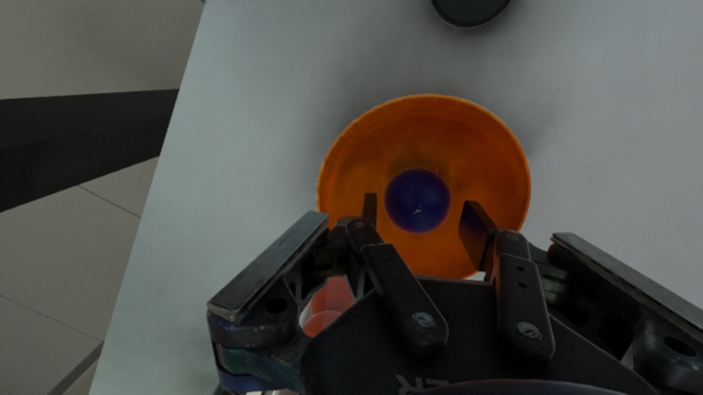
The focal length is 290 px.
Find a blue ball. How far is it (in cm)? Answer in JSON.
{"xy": [416, 191], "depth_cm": 16.9}
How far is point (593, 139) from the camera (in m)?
0.189
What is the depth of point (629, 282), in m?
0.090
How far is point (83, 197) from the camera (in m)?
1.114
